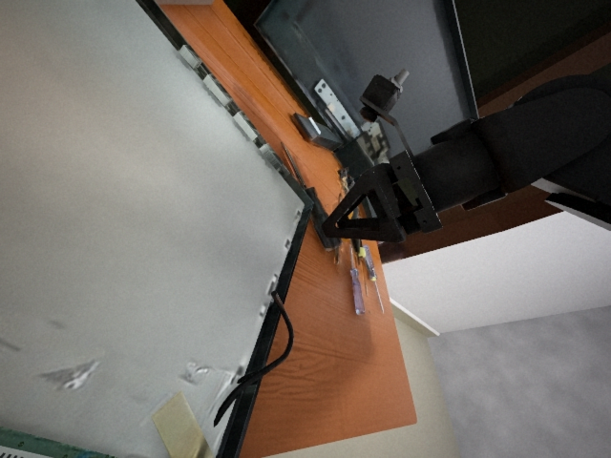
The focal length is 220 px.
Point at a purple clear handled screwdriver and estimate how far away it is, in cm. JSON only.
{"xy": [353, 271], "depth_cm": 27.9}
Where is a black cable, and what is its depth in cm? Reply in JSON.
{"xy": [248, 380], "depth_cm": 10.0}
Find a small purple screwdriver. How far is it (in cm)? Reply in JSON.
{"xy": [371, 268], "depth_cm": 33.2}
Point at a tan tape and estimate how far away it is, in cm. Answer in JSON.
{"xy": [179, 440], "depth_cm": 7.5}
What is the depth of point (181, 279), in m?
0.098
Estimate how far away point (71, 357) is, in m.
0.065
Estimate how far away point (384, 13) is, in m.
0.319
